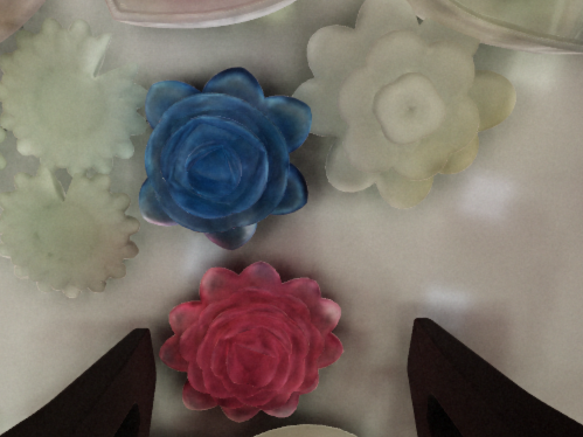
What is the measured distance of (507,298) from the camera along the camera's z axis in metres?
0.120

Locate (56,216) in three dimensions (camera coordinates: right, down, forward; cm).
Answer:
(-4.6, 0.0, 10.6)

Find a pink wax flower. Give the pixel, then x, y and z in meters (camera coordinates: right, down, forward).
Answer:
[251,353], at (-0.008, 0.027, 0.108)

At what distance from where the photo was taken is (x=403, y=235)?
11.4 cm

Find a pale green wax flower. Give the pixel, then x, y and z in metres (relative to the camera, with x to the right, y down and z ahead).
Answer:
(53, 77), at (-0.043, -0.026, 0.099)

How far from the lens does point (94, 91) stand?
10.0cm

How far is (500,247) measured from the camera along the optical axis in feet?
0.381

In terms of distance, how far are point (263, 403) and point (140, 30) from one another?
0.076m

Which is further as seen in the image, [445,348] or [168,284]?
[168,284]

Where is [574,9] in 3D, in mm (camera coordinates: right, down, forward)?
(44, -32, 87)

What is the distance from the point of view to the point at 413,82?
0.093 meters

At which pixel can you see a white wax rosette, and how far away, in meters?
(381, 118), 0.095 meters

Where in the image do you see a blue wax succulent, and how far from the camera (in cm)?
(188,161), 8.9 cm

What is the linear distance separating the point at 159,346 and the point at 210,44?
64 mm

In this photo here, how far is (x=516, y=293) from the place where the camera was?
12.0 cm

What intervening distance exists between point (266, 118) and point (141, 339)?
0.048 metres

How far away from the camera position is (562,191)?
113mm

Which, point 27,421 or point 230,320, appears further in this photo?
point 230,320

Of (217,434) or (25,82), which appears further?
(217,434)

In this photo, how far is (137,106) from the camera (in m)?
0.101

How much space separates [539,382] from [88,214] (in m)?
0.105
